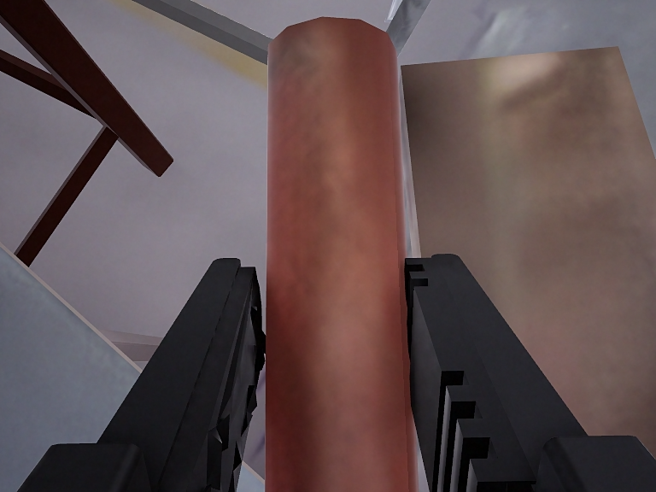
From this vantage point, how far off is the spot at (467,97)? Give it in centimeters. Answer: 8.7 cm.
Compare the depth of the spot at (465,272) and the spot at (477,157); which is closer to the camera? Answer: The spot at (465,272).
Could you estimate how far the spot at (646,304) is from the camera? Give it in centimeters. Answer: 7.8 cm.
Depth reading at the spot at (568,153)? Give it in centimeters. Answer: 8.4 cm.
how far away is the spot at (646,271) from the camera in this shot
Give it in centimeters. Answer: 7.9 cm.
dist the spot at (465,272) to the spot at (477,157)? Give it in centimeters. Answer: 2.9 cm.
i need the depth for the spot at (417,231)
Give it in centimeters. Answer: 8.5 cm.
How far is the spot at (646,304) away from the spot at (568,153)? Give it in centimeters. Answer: 2.6 cm.
